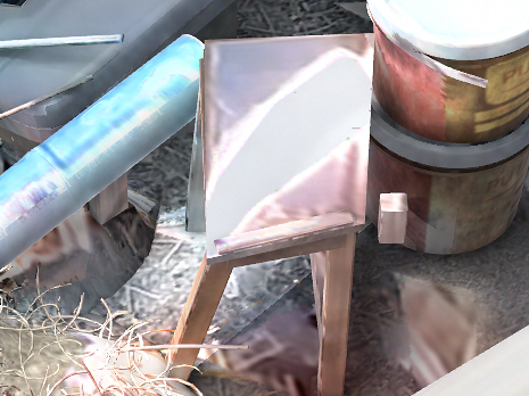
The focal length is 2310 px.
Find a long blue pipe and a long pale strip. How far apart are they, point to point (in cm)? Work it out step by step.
Long blue pipe: at (64, 173), depth ≈ 222.6 cm
Long pale strip: at (46, 43), depth ≈ 234.3 cm
Gap in the image plane ≈ 13.7 cm
Depth gap = 234.3 - 222.6 = 11.7 cm
Total distance = sqrt(gap in the image plane^2 + depth gap^2) = sqrt(13.7^2 + 11.7^2) = 18.0 cm
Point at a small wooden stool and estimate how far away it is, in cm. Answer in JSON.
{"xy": [245, 154], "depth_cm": 211.8}
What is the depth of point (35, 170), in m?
2.225
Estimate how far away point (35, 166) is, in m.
2.228
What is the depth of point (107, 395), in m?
2.157
